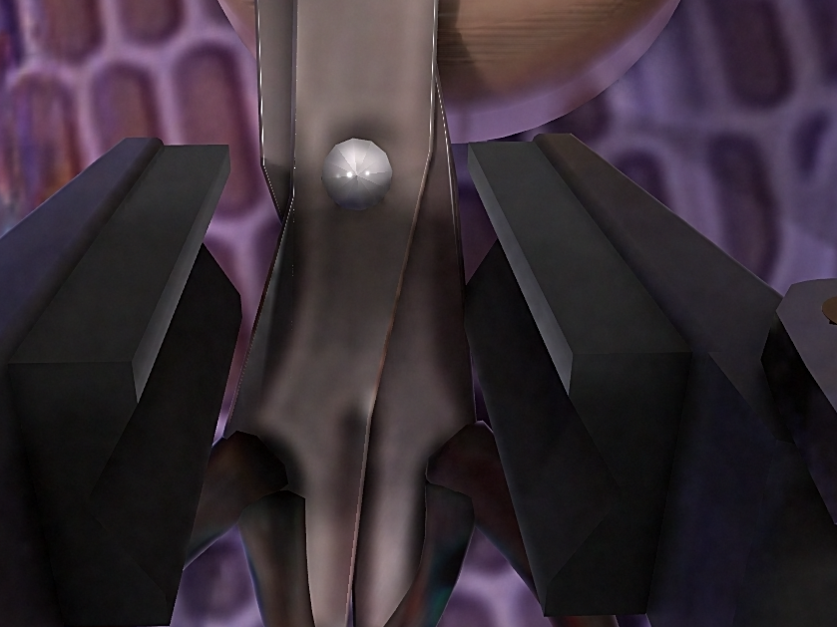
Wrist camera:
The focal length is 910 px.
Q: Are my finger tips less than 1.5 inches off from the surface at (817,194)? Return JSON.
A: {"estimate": false}
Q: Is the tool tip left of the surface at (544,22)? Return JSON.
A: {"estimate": true}
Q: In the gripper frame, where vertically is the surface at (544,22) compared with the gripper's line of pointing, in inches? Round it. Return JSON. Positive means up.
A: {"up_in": 1}
